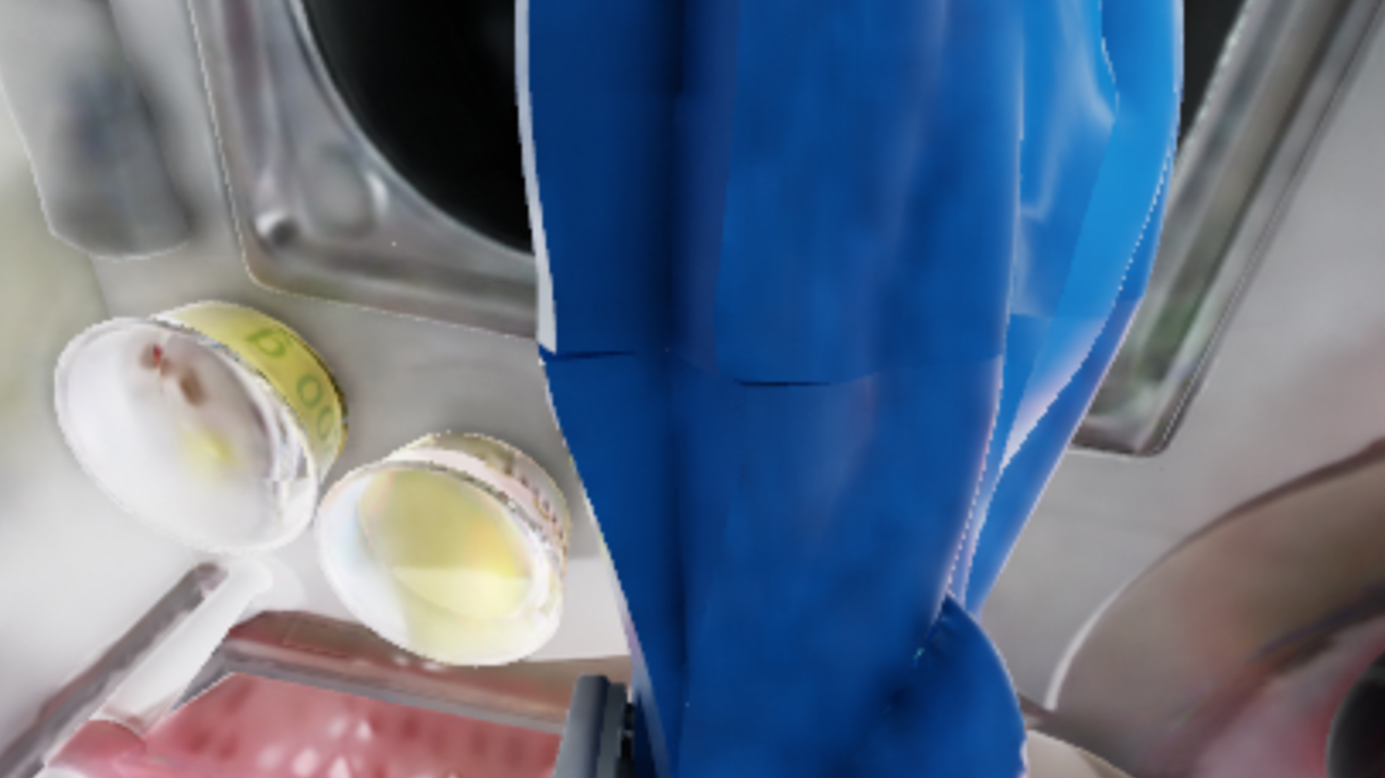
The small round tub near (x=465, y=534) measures 4.5 in across.
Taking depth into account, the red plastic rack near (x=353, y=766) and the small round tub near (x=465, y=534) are 4.5 in apart.
